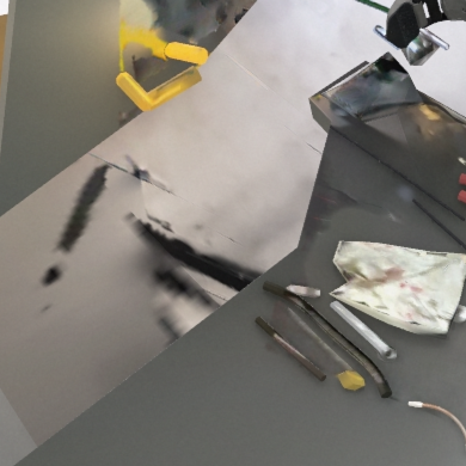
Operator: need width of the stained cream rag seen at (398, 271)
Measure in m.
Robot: Approx. 0.14 meters
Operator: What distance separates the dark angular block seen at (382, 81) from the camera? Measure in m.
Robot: Approx. 1.21 meters
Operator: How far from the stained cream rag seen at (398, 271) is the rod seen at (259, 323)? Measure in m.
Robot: Approx. 0.19 meters
